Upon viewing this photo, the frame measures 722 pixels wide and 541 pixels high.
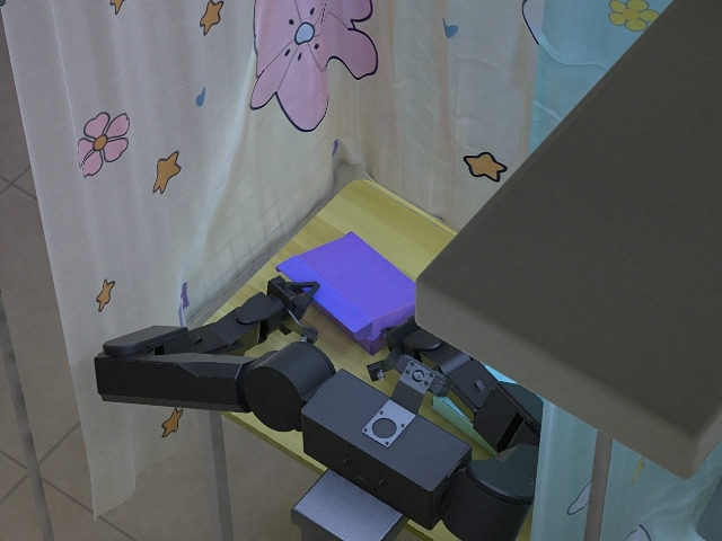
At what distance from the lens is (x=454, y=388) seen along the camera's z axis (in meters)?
4.115

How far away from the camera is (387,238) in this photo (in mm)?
4572

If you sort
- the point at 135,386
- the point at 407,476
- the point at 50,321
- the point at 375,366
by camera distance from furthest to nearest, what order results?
the point at 50,321
the point at 375,366
the point at 135,386
the point at 407,476

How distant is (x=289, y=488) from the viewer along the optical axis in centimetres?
508.9

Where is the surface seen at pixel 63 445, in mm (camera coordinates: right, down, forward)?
(-664, 392, 5165)

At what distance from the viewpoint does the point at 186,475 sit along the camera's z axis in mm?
5113

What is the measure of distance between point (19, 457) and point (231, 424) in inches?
18.78

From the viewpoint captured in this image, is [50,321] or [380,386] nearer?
[380,386]

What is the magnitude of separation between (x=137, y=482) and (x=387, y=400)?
150.3cm

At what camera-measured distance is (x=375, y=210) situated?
4617 millimetres

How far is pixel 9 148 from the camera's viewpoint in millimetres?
5716

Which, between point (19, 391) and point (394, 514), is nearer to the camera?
point (394, 514)

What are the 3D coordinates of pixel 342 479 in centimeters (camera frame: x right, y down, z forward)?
(-3.0, 34.1, 376.7)

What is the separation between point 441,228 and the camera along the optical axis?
458.7 centimetres

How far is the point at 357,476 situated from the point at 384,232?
94.4 cm

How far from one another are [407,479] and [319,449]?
0.621 ft

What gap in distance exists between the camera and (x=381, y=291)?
4392 millimetres
